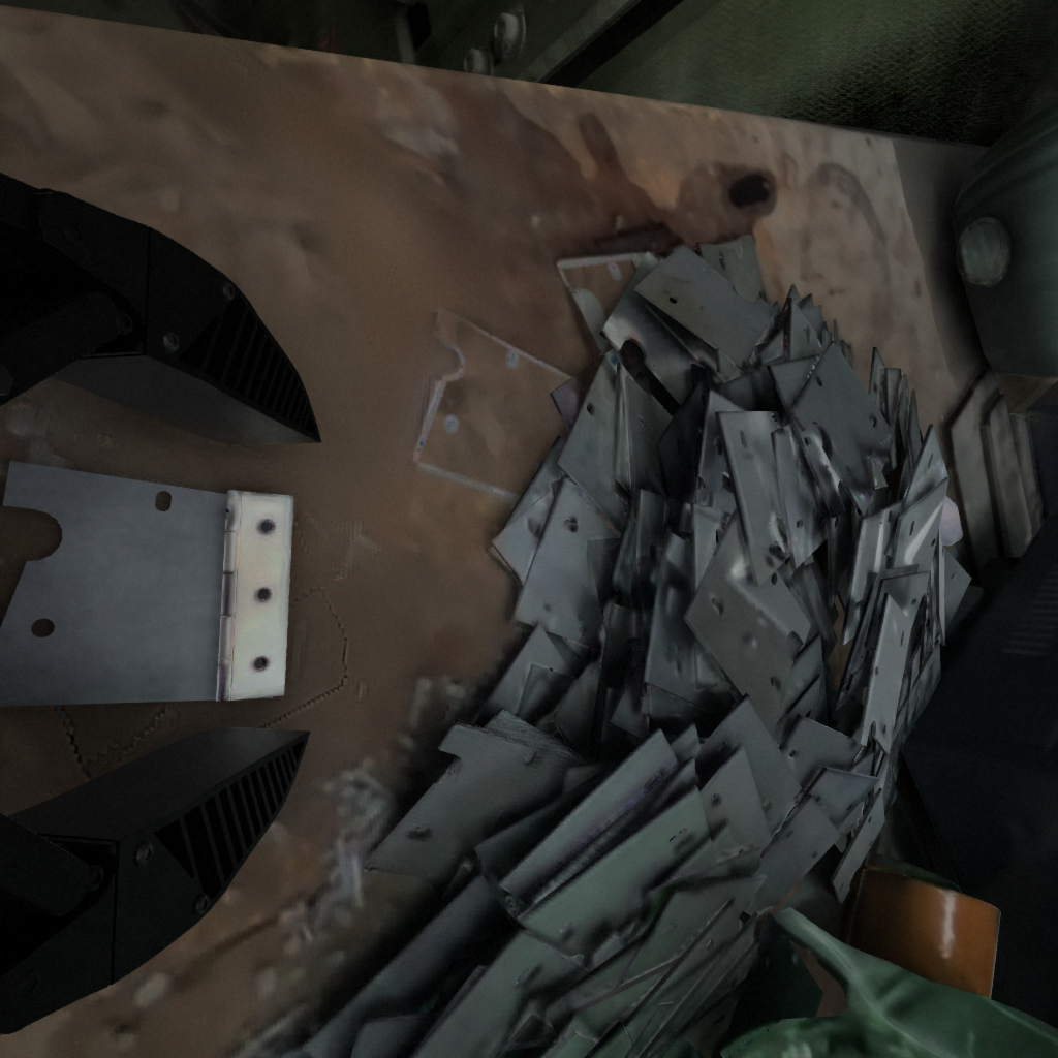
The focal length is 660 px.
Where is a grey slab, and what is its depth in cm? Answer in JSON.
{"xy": [985, 545], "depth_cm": 58.4}
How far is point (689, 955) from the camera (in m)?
0.231
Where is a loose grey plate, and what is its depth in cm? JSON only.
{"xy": [857, 648], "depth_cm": 30.3}
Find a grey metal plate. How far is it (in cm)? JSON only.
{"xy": [132, 599], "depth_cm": 17.1}
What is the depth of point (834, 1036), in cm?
23.2
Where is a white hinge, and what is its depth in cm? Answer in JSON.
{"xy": [265, 633], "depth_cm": 18.8}
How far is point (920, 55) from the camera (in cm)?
50.5
